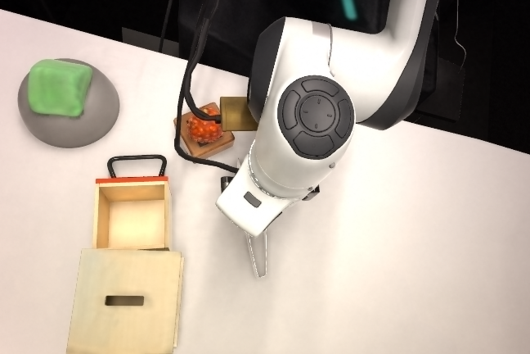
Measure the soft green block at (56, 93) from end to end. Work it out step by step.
Physical span ≈ 9.1 cm
Edges: (53, 114), (63, 61)
Span in the image = √((63 − 53)² + (114 − 61)²) = 54 px
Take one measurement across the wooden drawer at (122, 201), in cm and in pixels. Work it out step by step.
Physical span ≈ 12.1 cm
Edges: (95, 200), (171, 203)
Span in the image = √((171 − 95)² + (203 − 200)²) = 76 px
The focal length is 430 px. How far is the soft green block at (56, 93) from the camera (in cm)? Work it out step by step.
Distance = focal length × physical span / span in the image = 430 × 9.1 / 54 = 72.5 cm
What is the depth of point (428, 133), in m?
0.95
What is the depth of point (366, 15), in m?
0.94
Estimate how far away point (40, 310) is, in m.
0.70
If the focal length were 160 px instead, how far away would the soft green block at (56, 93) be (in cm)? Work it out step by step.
Distance = focal length × physical span / span in the image = 160 × 9.1 / 54 = 27.0 cm
